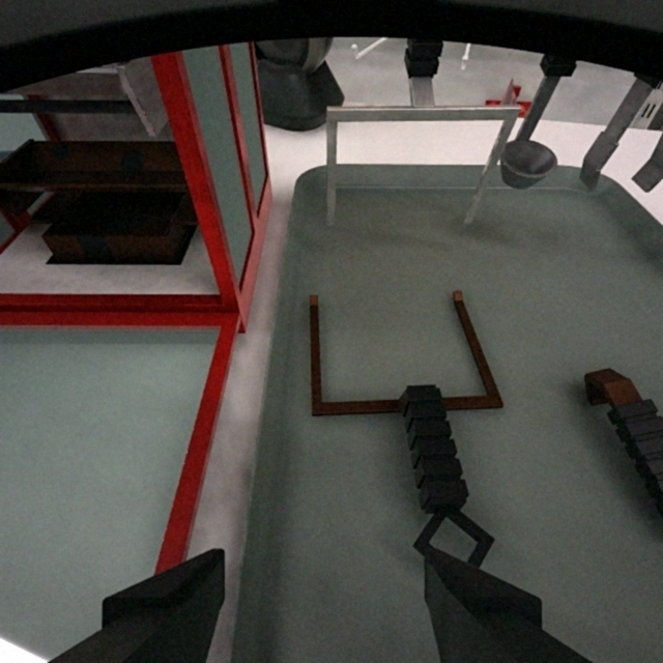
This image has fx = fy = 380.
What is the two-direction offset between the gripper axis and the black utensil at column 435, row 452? Right: 1.5 inches, then up: 0.6 inches
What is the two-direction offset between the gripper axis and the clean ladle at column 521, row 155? Right: 4.7 inches, then up: 6.6 inches
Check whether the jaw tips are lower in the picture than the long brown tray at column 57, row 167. Yes
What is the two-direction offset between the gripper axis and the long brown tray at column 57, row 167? Left: 6.4 inches, then up: 6.2 inches
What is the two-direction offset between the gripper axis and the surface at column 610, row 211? Right: 8.6 inches, then up: 6.0 inches
